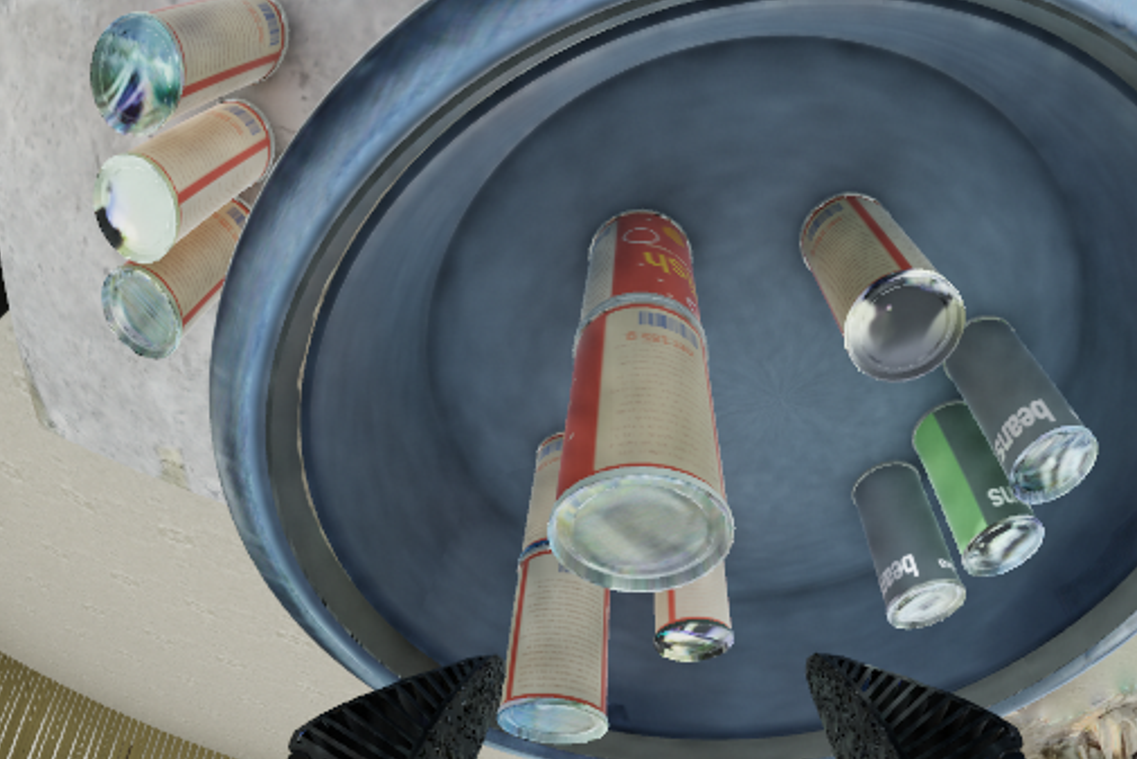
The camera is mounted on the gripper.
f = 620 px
Determine the physical width of the small can at x=633, y=356. Measure in inches. Leave out the unit. 1.7
